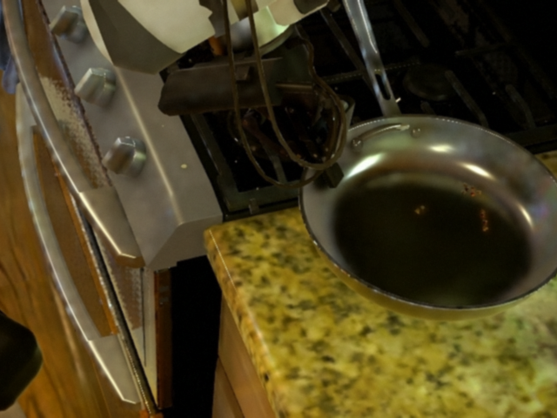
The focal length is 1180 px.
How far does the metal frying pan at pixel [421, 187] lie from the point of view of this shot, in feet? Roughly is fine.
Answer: Roughly 4 feet from the viewpoint.
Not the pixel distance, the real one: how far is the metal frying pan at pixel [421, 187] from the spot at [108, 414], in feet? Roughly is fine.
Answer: It's about 3 feet.
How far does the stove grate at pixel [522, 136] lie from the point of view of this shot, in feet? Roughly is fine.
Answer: It's roughly 5 feet from the lens.
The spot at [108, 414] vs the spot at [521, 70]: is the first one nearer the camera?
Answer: No.
